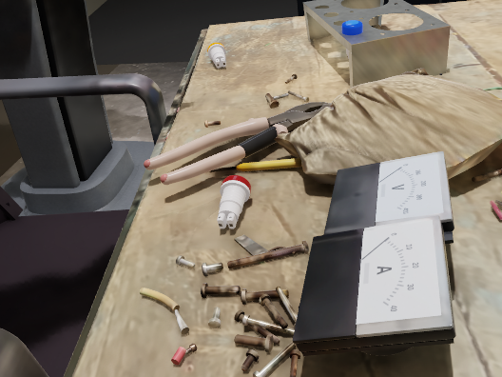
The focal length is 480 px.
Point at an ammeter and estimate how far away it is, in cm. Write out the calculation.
Position in the image: (385, 312)
Edge pixels: (300, 299), (449, 280)
Apparent span = sqrt((449 - 300)^2 + (299 - 280)^2) = 150 px
Actual span ≈ 8.9 cm
Distance from the camera = focal length * actual span / apparent span = 480 * 8.9 / 150 = 28.5 cm
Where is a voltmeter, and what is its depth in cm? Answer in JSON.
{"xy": [421, 189], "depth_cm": 34.8}
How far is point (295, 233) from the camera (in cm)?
39.9
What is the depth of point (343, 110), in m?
0.45
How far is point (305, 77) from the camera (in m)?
0.66
